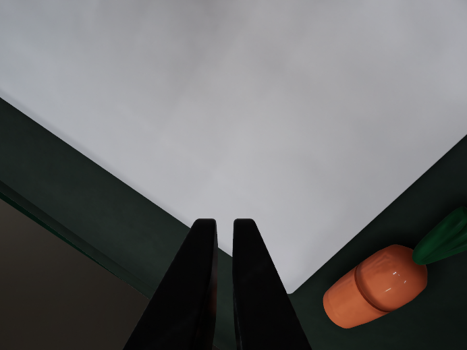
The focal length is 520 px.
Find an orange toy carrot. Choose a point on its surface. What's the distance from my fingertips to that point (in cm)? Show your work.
Where the fingertips would meet: at (225, 232), depth ≈ 10.9 cm
Orange toy carrot: at (380, 296), depth ≈ 37.6 cm
Ahead = object depth − fingertip depth = 37.6 − 10.9 = 26.7 cm
Right of the fingertips ≈ 9.9 cm
Down from the fingertips ≈ 8.5 cm
Distance = √(ahead² + right² + down²) = √(26.7² + 9.9² + 8.5²) = 29.7 cm
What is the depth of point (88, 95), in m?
0.408
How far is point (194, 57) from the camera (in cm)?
36.0
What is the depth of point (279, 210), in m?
0.408
